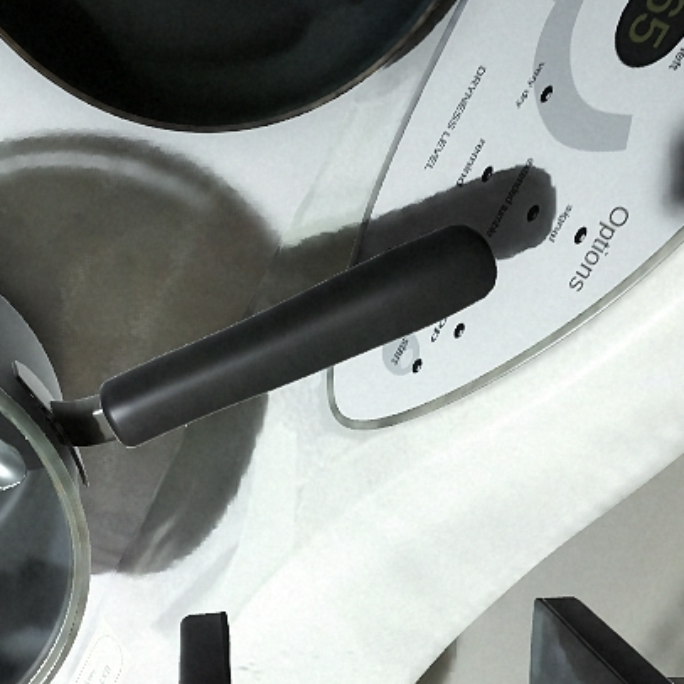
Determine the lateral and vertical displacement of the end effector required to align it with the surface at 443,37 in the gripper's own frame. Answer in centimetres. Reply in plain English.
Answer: Aligning the claw with the surface at 443,37 in the end effector's frame takes 7.1 cm to the right and 13.5 cm up.
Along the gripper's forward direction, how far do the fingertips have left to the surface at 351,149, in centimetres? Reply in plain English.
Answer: Measured along the approach axis, the fingertips are short of the surface at 351,149 by 27.9 cm.
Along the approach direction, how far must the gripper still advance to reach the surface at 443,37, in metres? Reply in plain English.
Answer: The forward offset of the surface at 443,37 from the gripper's fingertips along the gripper's axis is 0.256 m.
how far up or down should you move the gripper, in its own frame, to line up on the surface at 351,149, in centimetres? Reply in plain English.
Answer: For the arm to point straight at the surface at 351,149, its up/down shift in the gripper's own frame is 9.6 cm up.
